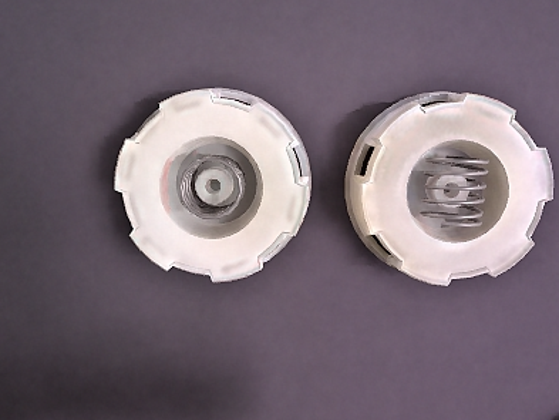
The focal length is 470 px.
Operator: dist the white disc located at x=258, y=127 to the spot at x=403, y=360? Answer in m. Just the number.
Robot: 0.102
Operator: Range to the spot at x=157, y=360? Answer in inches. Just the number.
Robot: 6.9
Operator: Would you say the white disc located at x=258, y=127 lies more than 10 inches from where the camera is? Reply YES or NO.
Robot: NO
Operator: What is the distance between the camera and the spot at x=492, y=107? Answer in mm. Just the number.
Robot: 144
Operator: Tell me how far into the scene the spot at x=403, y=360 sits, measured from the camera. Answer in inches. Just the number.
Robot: 6.9
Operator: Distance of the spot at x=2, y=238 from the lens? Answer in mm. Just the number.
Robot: 167
